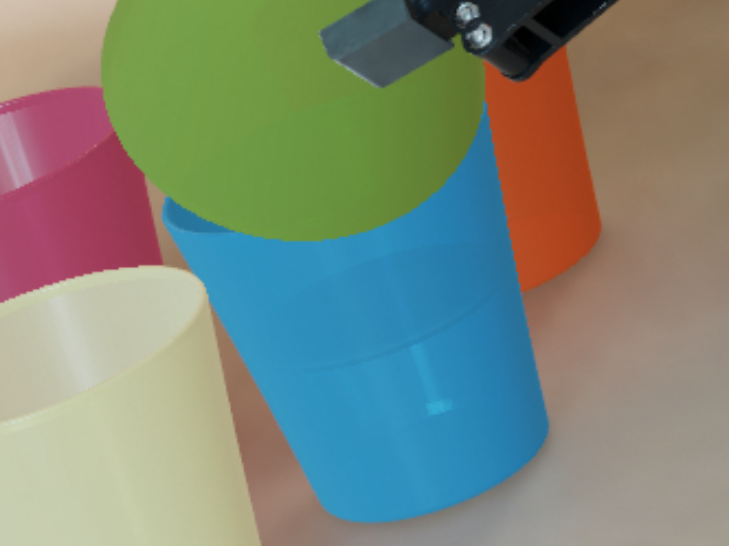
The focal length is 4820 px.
**Camera-to-point at <339, 60> range?**
roughly 89.6 cm

**The point at <481, 16> is how far from the point at <466, 31>?**
roughly 0.4 cm

**please estimate depth for the point at <429, 33>**
roughly 89.8 cm

**Range to the point at <466, 31>?**
roughly 88.5 cm

**Depth reading at the point at <587, 9>?**
roughly 89.2 cm

**Give me the direct distance from the point at <547, 53> to the point at <587, 9>.**
roughly 1.1 cm

**Give the depth of the point at <451, 16> relative to the camera.**
roughly 88.7 cm

